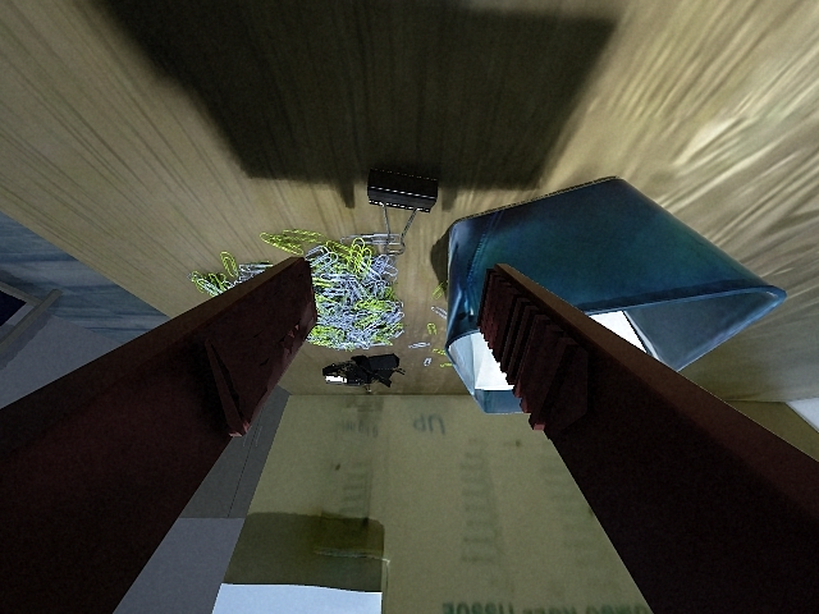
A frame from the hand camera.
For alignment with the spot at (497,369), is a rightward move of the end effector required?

Yes.

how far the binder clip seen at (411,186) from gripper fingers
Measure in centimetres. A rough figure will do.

About 9 cm.

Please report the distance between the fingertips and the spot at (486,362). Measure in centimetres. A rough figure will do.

About 15 cm.

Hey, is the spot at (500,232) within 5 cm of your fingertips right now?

No.

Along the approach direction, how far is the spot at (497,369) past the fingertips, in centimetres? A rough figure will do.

About 8 cm.

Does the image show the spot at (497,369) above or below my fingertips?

Below.

